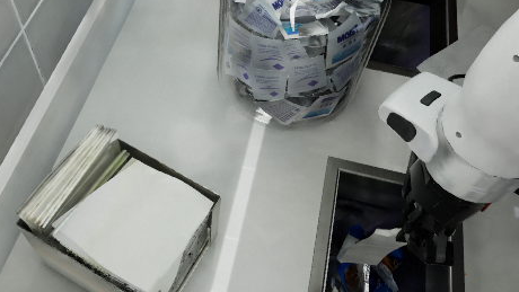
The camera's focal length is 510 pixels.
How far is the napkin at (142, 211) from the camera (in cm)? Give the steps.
Physical size ≈ 11.9 cm
Edges: (108, 269), (166, 173)
Apparent size = √((166 − 108)² + (269 − 173)²) = 112 px
Distance = focal length × physical size ÷ apparent size = 510 × 11.9 ÷ 112 = 54.2 cm
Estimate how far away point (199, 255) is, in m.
0.623
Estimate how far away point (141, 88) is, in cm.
76.9
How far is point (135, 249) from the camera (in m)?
0.517
